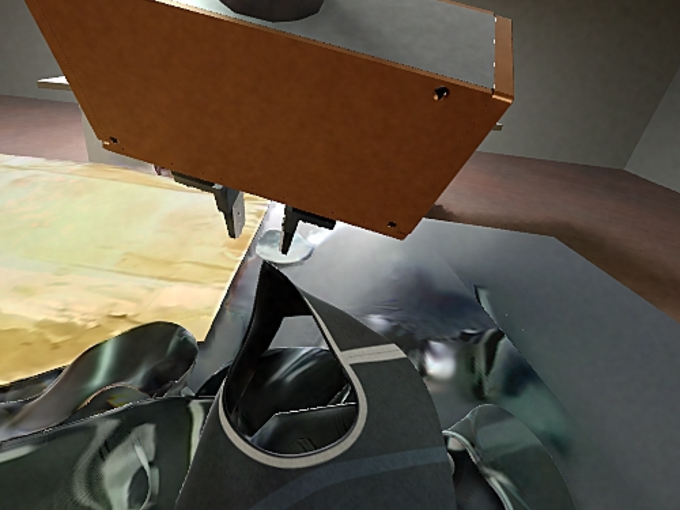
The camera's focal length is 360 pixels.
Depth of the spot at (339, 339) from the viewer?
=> 30.3 cm
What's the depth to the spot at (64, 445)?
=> 21.7 cm
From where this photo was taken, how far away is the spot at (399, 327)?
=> 55.9 cm
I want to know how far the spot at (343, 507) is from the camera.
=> 19.9 cm
